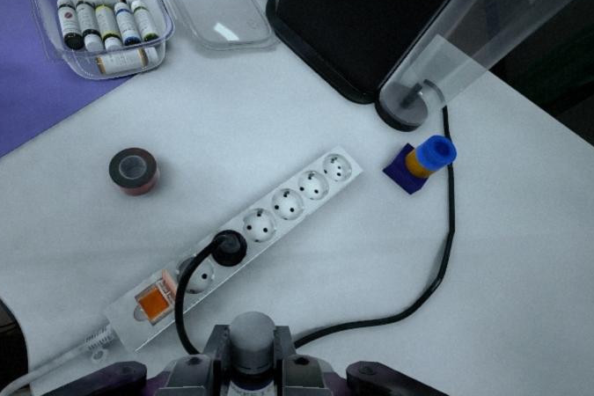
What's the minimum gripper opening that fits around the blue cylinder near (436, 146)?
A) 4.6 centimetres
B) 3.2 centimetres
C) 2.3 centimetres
A
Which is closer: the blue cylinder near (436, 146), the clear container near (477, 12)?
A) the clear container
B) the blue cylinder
A
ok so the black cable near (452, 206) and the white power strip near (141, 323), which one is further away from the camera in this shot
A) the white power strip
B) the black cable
B
